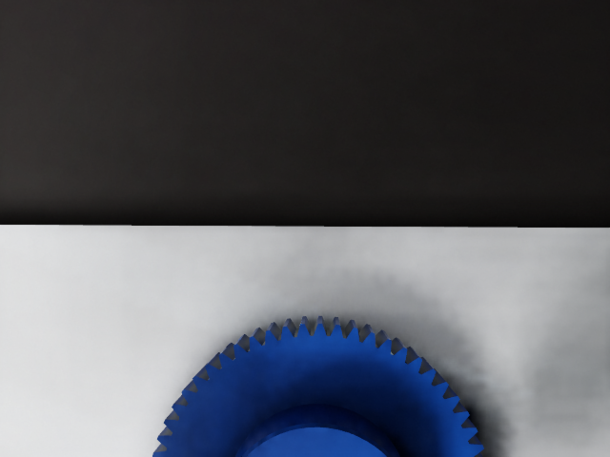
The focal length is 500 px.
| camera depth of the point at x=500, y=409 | 4.0 inches. |
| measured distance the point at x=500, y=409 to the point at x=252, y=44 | 3.6 inches. |
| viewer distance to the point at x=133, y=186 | 4.4 inches. |
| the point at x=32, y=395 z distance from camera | 4.1 inches. |
